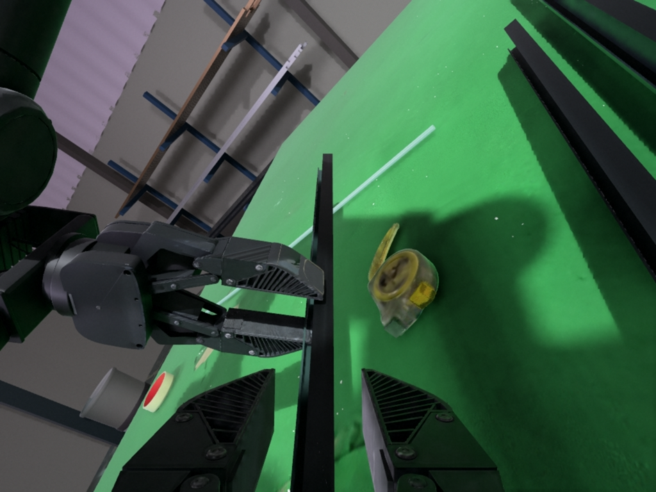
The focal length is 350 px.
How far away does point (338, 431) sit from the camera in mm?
292

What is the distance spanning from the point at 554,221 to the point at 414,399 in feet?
0.648

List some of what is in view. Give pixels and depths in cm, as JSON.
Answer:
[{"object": "black metal frame bar", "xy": [307, 455], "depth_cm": 16.5}, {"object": "tape measure", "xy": [391, 278], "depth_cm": 31.4}, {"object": "thin pale rod", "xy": [395, 157], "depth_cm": 51.4}, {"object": "tape roll", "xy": [165, 377], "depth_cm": 75.2}]

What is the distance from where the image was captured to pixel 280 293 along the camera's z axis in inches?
9.51

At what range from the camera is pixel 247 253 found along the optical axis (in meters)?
0.234

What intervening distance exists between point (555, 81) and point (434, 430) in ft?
0.937

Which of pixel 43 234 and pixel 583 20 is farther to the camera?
pixel 583 20

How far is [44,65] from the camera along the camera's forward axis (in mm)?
225

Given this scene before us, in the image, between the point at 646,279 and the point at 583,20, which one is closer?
the point at 646,279

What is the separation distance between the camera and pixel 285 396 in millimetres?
387

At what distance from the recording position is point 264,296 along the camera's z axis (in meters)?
0.632

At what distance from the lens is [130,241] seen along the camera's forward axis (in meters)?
0.250

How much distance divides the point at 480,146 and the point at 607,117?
121 mm

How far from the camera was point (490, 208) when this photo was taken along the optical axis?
1.015 feet

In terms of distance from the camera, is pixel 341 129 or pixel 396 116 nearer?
pixel 396 116

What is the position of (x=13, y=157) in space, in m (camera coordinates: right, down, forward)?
(-0.180, -0.051, 0.202)

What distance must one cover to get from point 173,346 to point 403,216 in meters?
0.811

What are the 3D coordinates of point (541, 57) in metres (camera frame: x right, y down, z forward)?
(0.184, -0.162, 0.304)
